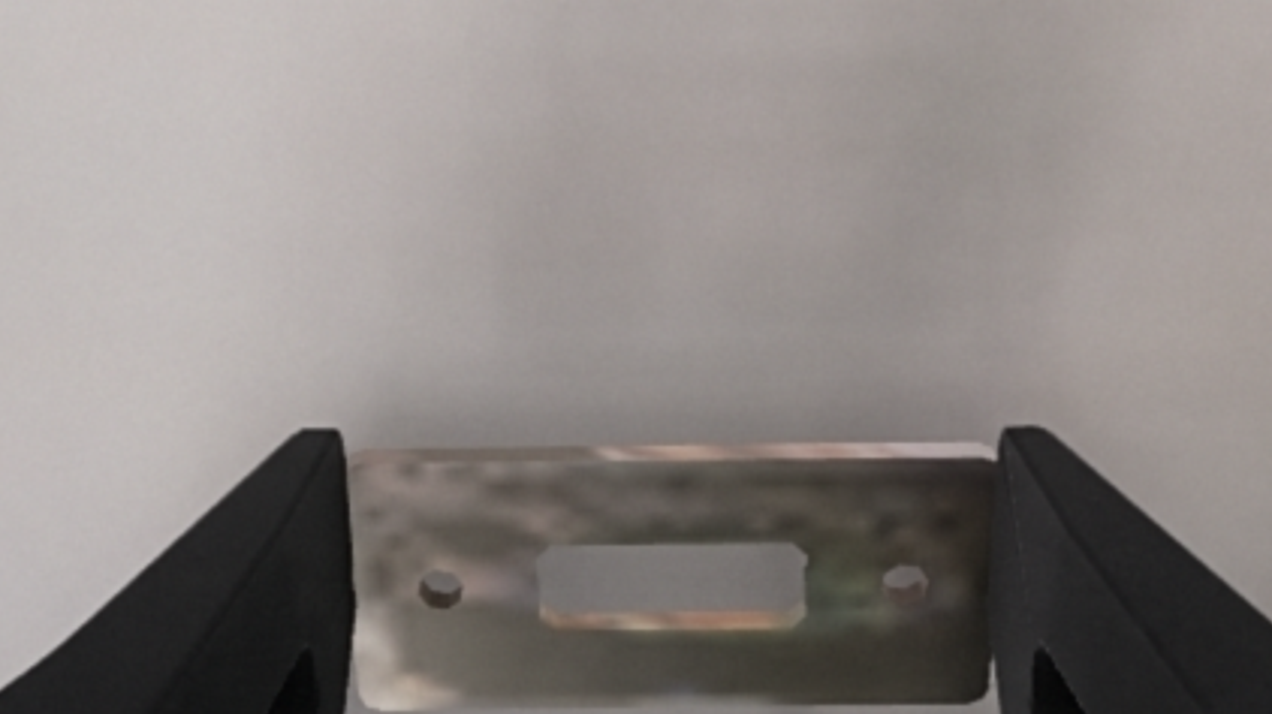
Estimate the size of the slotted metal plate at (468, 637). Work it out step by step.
True span ≈ 4.5 cm
Opposite edges: (352, 580), (988, 573)
Apparent span = √((988 - 352)² + (580 - 573)²) = 636 px
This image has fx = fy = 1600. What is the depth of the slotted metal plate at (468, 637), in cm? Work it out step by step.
Depth = focal length · true span / apparent span = 1600 · 4.5 / 636 = 11.3 cm
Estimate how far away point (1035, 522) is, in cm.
9.9
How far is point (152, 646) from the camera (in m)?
0.078
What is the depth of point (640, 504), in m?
0.112
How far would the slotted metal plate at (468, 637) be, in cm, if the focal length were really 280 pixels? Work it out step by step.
Depth = focal length · true span / apparent span = 280 · 4.5 / 636 = 2.0 cm
